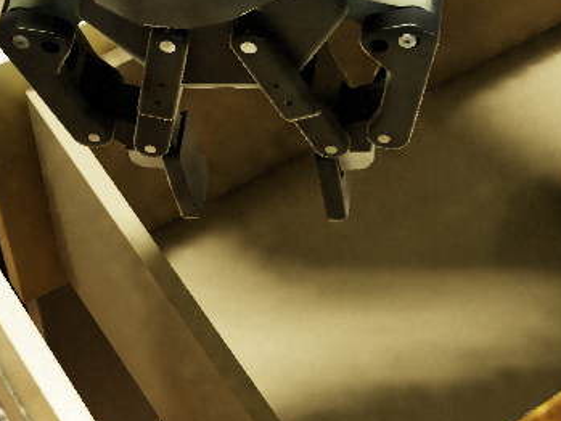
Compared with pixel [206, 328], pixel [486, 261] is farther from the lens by 20 cm.
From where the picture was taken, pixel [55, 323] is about 116 cm away.
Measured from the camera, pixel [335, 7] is 46 cm away.
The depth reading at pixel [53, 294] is 113 cm.
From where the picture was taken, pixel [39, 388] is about 65 cm away.
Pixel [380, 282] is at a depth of 87 cm.
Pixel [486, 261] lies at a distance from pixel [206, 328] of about 25 cm.
